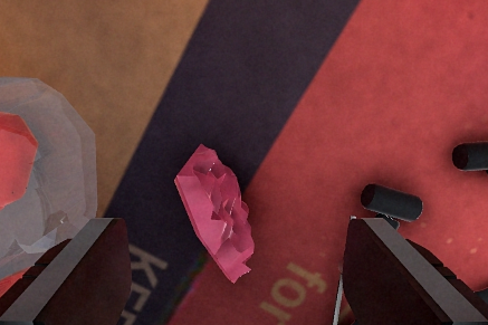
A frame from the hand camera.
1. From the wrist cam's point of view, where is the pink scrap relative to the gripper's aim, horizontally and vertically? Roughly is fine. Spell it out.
One centimetre left, zero centimetres up
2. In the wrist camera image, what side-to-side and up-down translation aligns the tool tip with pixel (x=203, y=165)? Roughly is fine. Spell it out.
One centimetre left, one centimetre up
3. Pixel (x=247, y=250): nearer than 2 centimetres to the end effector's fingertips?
Nope
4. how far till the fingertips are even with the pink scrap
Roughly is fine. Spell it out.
Four centimetres
